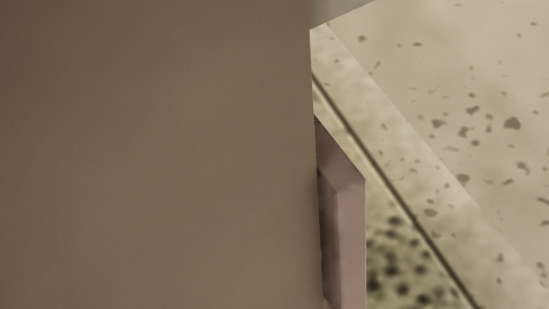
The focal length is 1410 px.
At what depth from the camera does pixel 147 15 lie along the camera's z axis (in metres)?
0.608

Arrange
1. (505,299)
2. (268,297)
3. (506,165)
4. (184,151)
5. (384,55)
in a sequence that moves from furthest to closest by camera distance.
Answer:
(384,55) > (506,165) > (505,299) > (268,297) > (184,151)

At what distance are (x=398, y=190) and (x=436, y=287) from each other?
0.380ft

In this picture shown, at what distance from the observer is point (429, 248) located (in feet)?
4.434

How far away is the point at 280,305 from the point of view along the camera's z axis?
2.803ft

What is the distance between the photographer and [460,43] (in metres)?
1.504

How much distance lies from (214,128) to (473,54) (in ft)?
2.767

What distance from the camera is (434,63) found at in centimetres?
148.9

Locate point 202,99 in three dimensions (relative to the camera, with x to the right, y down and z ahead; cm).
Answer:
(-3.4, -2.6, 67.0)

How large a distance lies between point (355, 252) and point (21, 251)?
219mm

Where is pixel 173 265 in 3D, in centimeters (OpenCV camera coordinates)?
(-5.4, 6.0, 75.9)

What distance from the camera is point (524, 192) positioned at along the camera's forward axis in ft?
4.542

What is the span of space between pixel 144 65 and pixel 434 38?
2.999 ft

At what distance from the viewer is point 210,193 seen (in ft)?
2.392

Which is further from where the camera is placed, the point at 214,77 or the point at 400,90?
the point at 400,90

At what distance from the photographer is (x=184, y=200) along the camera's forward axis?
72.1 centimetres

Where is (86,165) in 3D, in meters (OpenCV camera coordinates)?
(-0.088, 0.005, 0.658)

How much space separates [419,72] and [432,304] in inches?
11.12

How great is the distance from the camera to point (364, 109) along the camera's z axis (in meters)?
1.457

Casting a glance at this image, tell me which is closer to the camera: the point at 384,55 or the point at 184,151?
the point at 184,151

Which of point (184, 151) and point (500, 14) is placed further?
point (500, 14)

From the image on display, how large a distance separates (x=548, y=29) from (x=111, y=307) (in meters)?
0.872

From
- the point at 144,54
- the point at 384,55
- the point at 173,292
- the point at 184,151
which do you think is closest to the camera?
the point at 144,54
